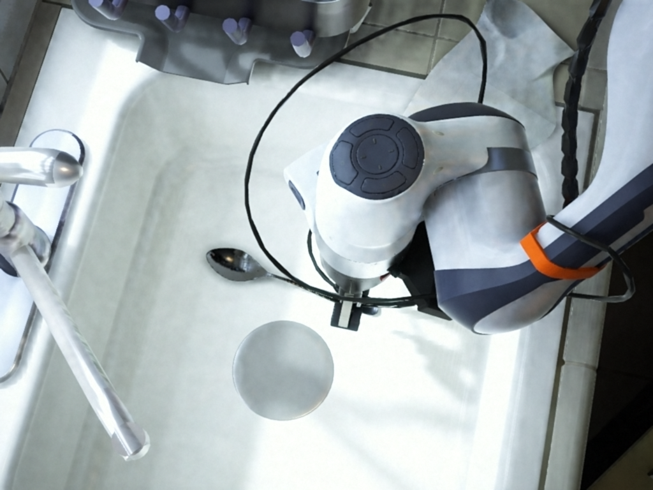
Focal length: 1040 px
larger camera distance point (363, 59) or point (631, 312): Point (631, 312).
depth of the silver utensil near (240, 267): 46.1 inches.
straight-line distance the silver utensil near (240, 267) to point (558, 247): 20.1 inches.
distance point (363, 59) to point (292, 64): 3.2 inches.
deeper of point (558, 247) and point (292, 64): Point (292, 64).
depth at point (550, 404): 36.8 inches.
